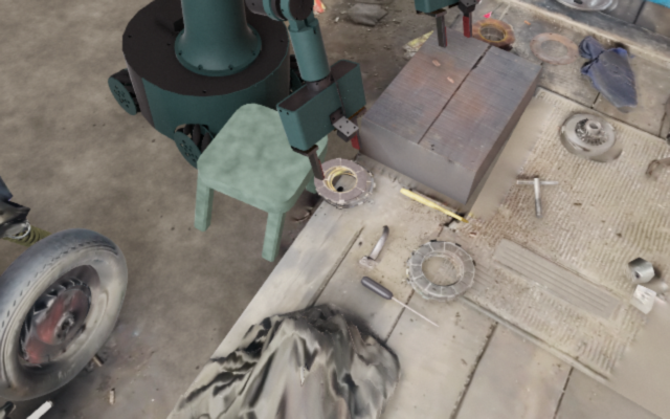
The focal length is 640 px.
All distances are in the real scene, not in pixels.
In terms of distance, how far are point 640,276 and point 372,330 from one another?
1.511ft

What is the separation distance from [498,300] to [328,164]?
0.388m

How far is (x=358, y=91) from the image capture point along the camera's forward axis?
3.413ft

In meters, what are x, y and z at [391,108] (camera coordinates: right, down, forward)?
(0.103, -0.186, 1.177)

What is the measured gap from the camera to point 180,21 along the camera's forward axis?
187.7cm

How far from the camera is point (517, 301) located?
105.8 cm

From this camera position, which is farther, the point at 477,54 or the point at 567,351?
the point at 477,54

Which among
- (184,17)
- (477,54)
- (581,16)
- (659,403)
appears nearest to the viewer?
(659,403)

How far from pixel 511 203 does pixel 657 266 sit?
0.269 m

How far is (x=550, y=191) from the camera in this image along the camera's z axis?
1.197 metres

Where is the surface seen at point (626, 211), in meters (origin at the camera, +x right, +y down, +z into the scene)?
(0.537, 0.003, 1.178)

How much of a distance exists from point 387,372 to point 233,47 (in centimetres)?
113.7

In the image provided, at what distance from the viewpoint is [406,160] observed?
3.852ft

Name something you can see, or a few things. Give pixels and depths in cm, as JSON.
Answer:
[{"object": "navy blue rag", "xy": [608, 71], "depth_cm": 137.9}, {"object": "steel bush", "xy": [635, 268], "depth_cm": 107.5}, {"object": "dark block", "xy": [490, 83], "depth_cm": 122.8}]

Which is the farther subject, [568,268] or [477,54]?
[477,54]

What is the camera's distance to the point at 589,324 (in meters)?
1.040

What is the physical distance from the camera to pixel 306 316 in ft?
3.334

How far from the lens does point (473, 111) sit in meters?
1.182
